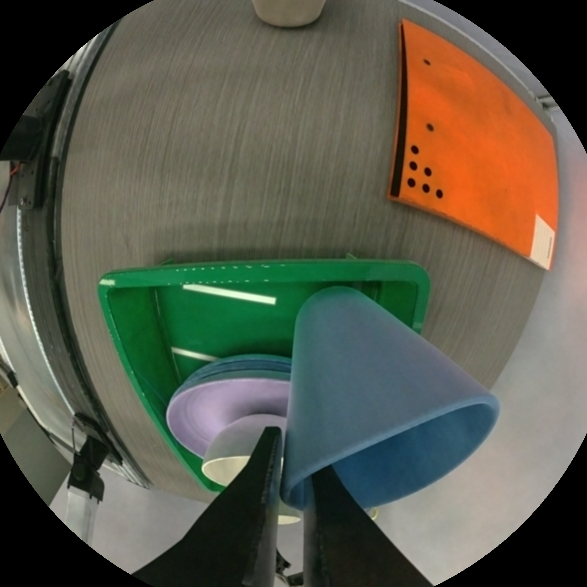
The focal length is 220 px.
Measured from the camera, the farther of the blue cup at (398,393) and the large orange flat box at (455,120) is the large orange flat box.
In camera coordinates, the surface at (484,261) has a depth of 7.6 in.
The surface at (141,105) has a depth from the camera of 5.0 in.
